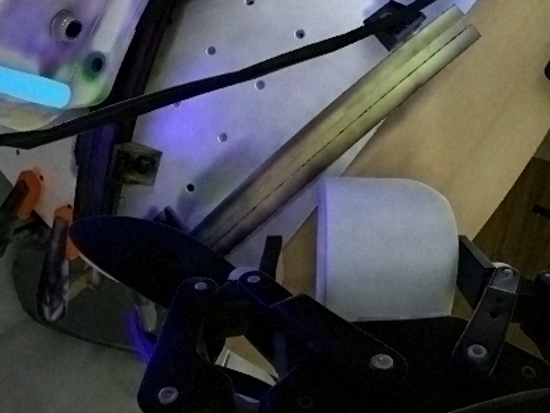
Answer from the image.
> In the gripper's frame of reference, is the spot at pixel 259,213 up or down from the jaws' axis, and how much in cm? Just the number. Use signs: + is down.
-1.2
> Need the left-right offset of the spot at pixel 264,133 wrt the fingertips. [cm] Just the number. Count right as positive.
-5.7
> how much to nudge the hand left or right for the spot at pixel 259,213
[cm] Just the number. Positive means right.
-5.8
> Estimate the left/right move needed to align the gripper with the spot at pixel 119,16. [cm] Just the number. Use signs: + is right.
-13.8
> How far is the spot at pixel 119,16 from the tool's pointing line, up or down, in the wrist camera image in cm? Just the number. Count down as positive.
-13.0
> How far in front of the tool tip does the spot at pixel 119,16 sit along the gripper's axis, ignoring sideways offset in cm? Just the number.
1.2
